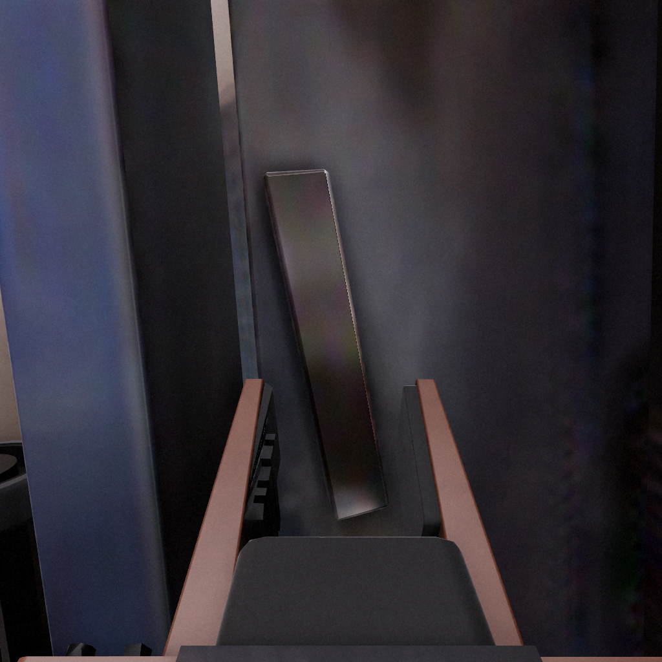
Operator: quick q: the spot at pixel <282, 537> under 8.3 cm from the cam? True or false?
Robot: true
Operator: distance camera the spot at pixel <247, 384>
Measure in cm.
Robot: 12.1 cm
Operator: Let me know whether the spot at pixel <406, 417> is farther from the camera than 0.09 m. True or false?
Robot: true
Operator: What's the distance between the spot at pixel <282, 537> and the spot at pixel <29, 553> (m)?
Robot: 0.755 m
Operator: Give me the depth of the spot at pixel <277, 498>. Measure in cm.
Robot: 11.5 cm
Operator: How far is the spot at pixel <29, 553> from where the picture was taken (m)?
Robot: 0.660 m
